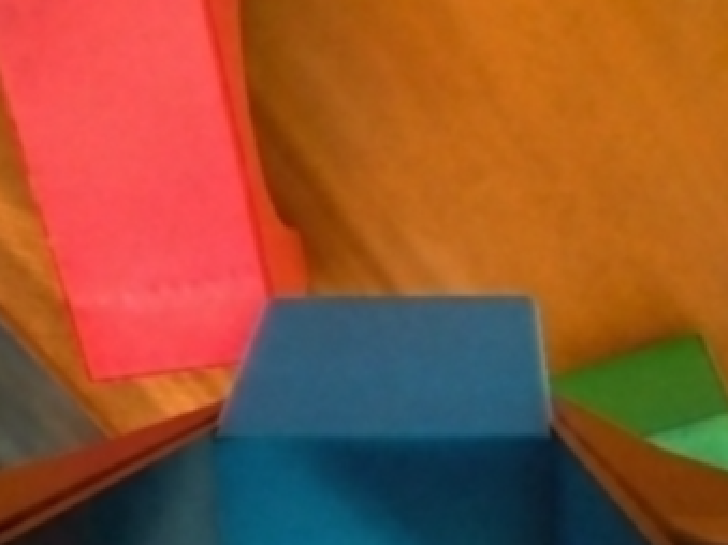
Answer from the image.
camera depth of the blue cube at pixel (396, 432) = 10 cm
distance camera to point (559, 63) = 19 cm
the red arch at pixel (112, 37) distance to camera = 16 cm
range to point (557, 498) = 10 cm
